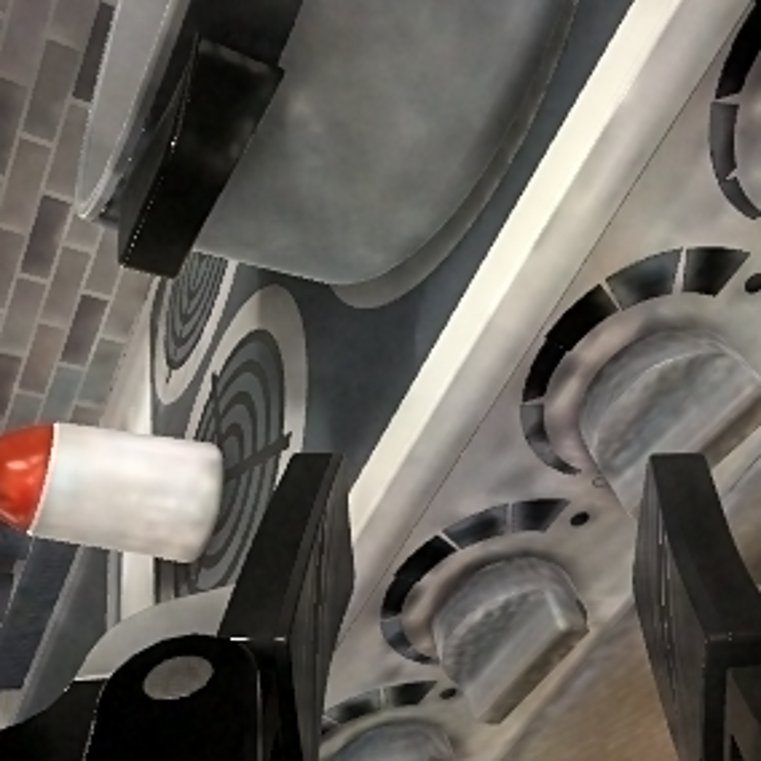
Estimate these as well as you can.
Q1. I'd like the distance from the camera to the red capped shaker.
A1. 0.225 m

Q2. I'm trying to aim at pixel column 411, row 288 — tell me the sideways and up/down shift.
A2. 0.017 m left and 0.010 m up

Q3. Which horizontal and vertical shift centers the end effector on pixel column 478, row 140?
A3. 0.003 m left and 0.041 m up

Q4. Which way should the end effector shift to line up with the red capped shaker, left or right?
A4. left

Q5. Ignoring left-right and up-down, how far ahead of the fingers along the gripper's pointing direction is pixel column 478, row 140?
A5. 0.051 m

Q6. gripper pushed 0.1 m where it points... still short of pixel column 411, row 288? Write 1 for yes and 0 for no.
A6. 0

